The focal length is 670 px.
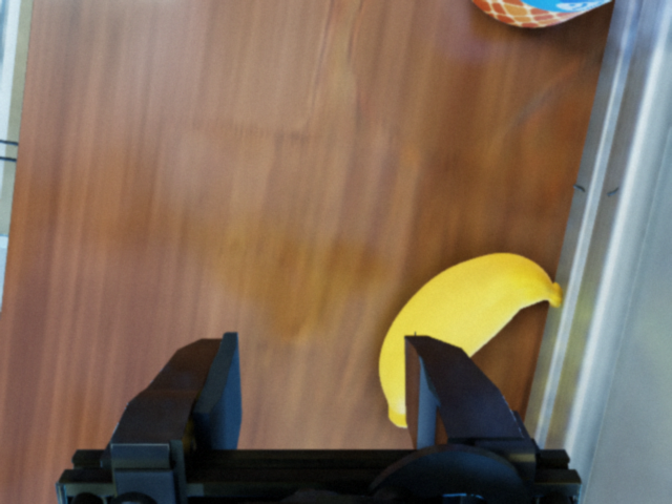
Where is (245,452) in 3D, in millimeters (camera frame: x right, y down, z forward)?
(-18, 40, 134)

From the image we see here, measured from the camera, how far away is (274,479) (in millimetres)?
126

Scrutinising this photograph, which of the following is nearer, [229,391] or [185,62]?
[229,391]

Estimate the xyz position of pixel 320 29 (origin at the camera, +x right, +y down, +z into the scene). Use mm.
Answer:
(-5, -79, 236)

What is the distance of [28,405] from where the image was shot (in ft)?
0.816

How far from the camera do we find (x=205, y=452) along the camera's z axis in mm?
134

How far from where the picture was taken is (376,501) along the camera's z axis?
11.0 cm

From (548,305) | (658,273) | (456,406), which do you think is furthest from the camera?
(548,305)

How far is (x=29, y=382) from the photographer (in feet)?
0.812

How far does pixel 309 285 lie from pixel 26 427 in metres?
0.119

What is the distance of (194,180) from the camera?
0.790 ft

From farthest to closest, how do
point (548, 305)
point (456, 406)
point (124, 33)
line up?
point (548, 305) → point (124, 33) → point (456, 406)

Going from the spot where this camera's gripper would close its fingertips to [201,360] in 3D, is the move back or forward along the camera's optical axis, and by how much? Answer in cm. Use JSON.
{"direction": "back", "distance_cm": 1.9}

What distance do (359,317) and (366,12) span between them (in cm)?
11.1

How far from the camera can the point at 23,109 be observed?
23.3 centimetres

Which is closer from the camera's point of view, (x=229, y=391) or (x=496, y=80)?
(x=229, y=391)

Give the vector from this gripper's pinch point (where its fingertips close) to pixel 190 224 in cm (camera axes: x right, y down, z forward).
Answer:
(-5.0, -4.2, 7.1)

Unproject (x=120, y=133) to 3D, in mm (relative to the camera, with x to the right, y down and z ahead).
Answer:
(-77, -42, 237)

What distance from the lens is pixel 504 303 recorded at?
0.756 feet

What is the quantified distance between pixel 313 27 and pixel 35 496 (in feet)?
0.668

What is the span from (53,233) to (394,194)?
0.125 metres

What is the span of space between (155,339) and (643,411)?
16.7 cm

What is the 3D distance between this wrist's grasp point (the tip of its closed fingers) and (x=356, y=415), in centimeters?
9.3

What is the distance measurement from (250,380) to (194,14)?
0.442 ft

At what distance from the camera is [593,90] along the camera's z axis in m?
0.246

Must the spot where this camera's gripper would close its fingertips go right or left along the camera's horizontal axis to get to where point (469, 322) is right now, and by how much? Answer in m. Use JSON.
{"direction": "right", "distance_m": 0.048}
